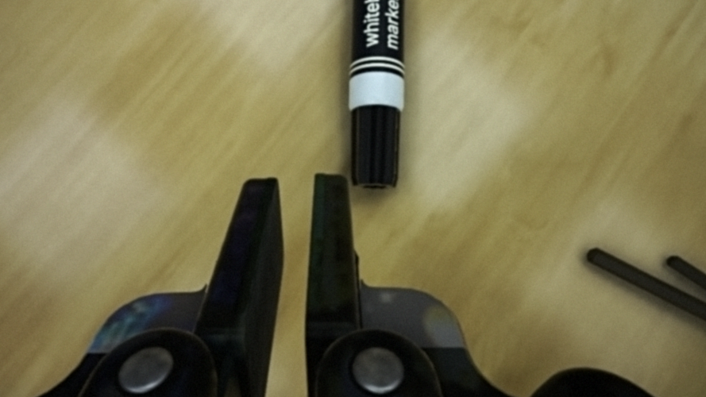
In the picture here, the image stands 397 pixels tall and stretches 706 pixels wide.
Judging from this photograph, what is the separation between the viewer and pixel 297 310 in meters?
0.147

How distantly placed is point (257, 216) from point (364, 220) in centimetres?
8.7

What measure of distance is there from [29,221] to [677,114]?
238 millimetres

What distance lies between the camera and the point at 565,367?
5.99 inches

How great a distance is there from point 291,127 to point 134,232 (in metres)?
0.066

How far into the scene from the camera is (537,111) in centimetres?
16.1

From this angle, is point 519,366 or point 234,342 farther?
point 519,366

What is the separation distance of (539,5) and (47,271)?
20.4 cm

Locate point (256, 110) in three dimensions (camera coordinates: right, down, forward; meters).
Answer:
(-0.035, -0.032, 0.153)

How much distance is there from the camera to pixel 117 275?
14.3cm

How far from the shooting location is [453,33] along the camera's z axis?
0.531ft

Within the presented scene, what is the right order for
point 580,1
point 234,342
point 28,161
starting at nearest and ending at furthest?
point 234,342 < point 28,161 < point 580,1

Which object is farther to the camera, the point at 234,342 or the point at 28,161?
the point at 28,161

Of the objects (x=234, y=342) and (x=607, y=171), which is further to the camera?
(x=607, y=171)

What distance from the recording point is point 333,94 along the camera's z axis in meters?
0.156

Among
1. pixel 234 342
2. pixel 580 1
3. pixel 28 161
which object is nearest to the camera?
pixel 234 342

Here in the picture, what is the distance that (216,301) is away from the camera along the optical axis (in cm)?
5.2

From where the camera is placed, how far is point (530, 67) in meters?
0.163

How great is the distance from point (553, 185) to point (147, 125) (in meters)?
0.149

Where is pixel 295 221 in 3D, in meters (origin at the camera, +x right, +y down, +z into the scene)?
(-0.020, 0.008, 0.150)

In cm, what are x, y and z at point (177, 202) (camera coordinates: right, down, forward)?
(-6.2, 0.1, 14.7)

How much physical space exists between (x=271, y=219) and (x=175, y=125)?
0.098m

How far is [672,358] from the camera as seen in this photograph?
0.156m
